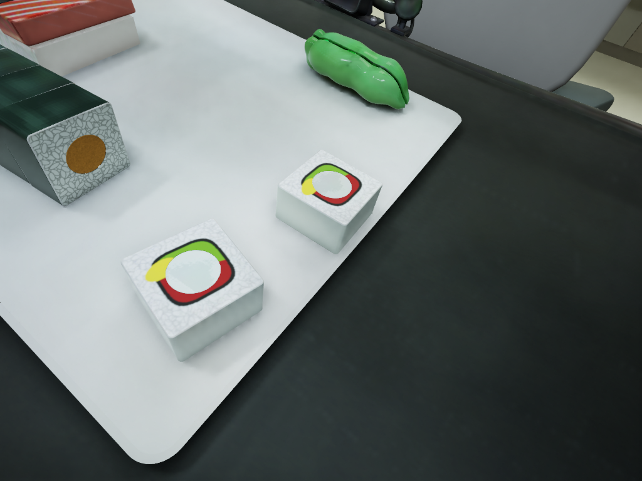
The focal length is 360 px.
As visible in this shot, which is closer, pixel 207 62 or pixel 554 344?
pixel 554 344

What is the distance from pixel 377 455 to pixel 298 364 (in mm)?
42

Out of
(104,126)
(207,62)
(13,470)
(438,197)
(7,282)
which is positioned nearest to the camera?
(13,470)

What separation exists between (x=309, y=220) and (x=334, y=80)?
143mm

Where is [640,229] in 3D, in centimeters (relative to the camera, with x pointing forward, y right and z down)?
(22.6, 20.1, -0.7)

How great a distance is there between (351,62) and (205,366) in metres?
0.21

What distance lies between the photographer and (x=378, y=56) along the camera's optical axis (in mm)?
245

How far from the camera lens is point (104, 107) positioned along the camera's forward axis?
0.15 meters

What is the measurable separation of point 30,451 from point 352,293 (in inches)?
4.92

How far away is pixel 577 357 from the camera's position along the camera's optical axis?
6.37 inches

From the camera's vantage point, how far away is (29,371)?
0.413 ft

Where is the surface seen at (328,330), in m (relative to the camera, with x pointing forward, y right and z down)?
(0.152, 0.003, 0.038)

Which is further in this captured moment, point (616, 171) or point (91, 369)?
point (616, 171)

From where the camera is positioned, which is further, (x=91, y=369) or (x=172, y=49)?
(x=172, y=49)

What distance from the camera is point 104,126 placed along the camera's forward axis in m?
0.16

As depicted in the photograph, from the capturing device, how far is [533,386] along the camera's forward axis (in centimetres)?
15.0

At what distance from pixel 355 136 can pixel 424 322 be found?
0.412 feet

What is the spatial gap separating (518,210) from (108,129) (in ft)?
0.74

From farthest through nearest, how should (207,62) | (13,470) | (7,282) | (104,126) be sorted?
(207,62), (104,126), (7,282), (13,470)

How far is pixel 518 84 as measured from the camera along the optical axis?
0.34m

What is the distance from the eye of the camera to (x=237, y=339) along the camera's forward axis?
0.445 ft

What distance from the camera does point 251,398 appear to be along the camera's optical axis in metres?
0.13

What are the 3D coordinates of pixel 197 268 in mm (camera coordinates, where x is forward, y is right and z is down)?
(128, -44, 10)
